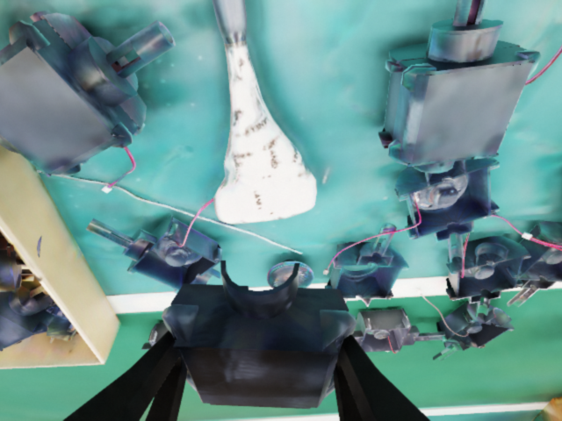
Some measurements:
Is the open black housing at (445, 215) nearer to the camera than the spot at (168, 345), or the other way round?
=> spot at (168, 345)
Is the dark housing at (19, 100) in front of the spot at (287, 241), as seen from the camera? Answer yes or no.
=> yes
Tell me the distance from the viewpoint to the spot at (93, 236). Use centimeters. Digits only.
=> 29.0
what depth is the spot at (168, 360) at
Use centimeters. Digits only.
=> 10.4
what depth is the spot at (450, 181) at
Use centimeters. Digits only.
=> 24.5
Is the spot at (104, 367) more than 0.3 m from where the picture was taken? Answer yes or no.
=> yes
